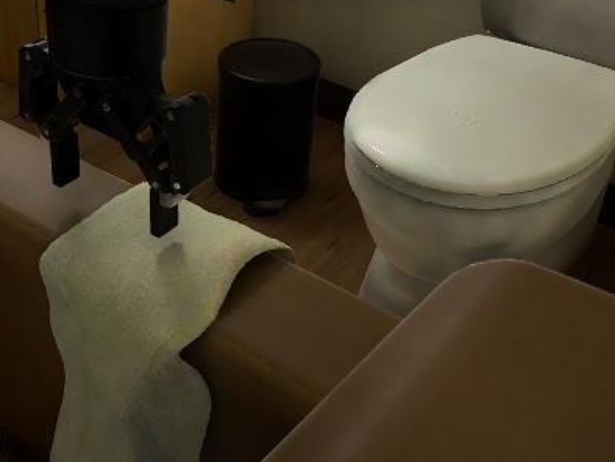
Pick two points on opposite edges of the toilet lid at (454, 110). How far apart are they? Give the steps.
True span ≈ 35.2 cm
Edges: (362, 87), (607, 148)
Span in pixels = √((607 - 362)² + (148 - 87)²) = 252 px
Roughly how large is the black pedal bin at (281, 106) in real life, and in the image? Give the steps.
True span ≈ 36.4 cm
Edges: (264, 216), (270, 37)
Span in pixels = √((270 - 264)² + (216 - 37)²) = 179 px
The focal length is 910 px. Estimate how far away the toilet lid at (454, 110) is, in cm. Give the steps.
Depth = focal length · true span / span in pixels = 910 · 35.2 / 252 = 127.1 cm
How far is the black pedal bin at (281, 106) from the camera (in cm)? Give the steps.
Depth = focal length · true span / span in pixels = 910 · 36.4 / 179 = 185.1 cm
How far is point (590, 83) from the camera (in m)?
1.381
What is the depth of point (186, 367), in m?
0.558
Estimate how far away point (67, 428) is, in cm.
67.6
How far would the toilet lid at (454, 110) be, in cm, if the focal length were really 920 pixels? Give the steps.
Depth = focal length · true span / span in pixels = 920 · 35.2 / 252 = 128.5 cm
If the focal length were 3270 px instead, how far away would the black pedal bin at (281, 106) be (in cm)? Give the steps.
Depth = focal length · true span / span in pixels = 3270 · 36.4 / 179 = 665.0 cm
